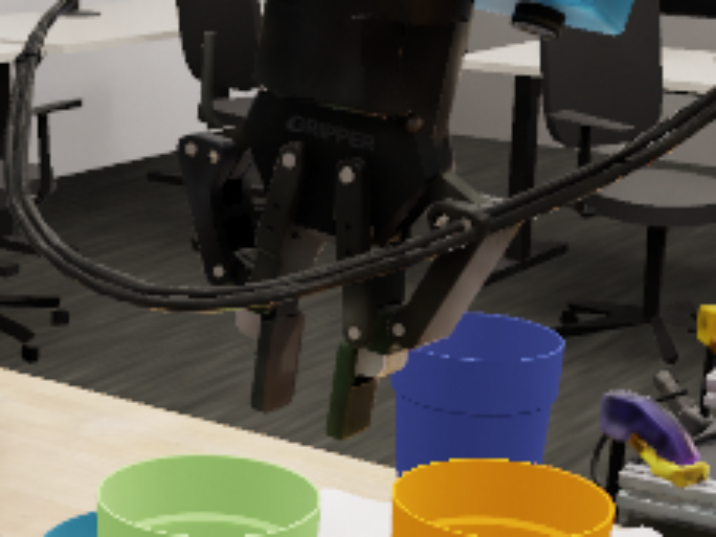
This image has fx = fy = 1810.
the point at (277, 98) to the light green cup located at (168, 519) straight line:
195 mm.
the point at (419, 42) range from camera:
623 mm.
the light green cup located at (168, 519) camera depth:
750 mm.
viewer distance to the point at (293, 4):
620 mm.
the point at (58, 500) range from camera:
1098 mm.
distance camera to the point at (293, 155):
653 mm.
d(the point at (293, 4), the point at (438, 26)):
50 mm.
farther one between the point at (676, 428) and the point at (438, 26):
The point at (676, 428).
